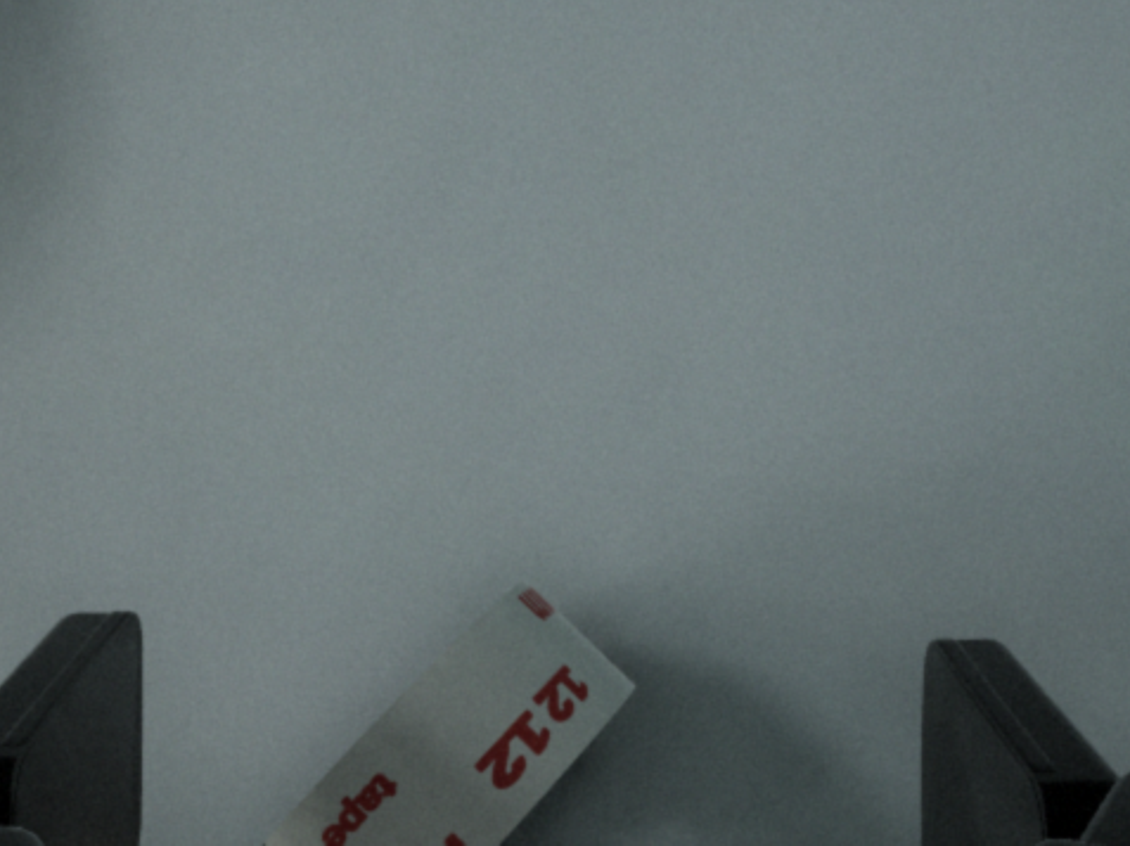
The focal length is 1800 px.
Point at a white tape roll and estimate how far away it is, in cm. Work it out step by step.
Position in the image: (479, 752)
Edge pixels: (388, 706), (515, 826)
Apparent span = sqrt((515 - 388)^2 + (826 - 706)^2) = 175 px
Physical span: about 1.6 cm
Depth = focal length * physical span / apparent span = 1800 * 1.6 / 175 = 16.5 cm
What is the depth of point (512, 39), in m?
0.227
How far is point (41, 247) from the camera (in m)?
0.223
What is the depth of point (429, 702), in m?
0.165
